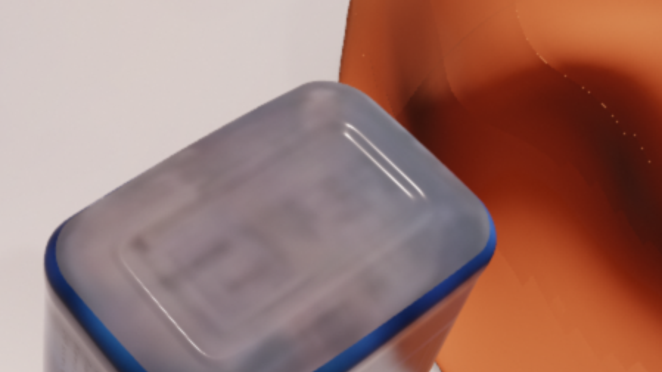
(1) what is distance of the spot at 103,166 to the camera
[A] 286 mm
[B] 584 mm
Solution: [A]
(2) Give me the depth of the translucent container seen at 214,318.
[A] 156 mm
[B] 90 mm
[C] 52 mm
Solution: [A]
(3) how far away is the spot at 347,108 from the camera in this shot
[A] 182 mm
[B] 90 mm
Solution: [A]
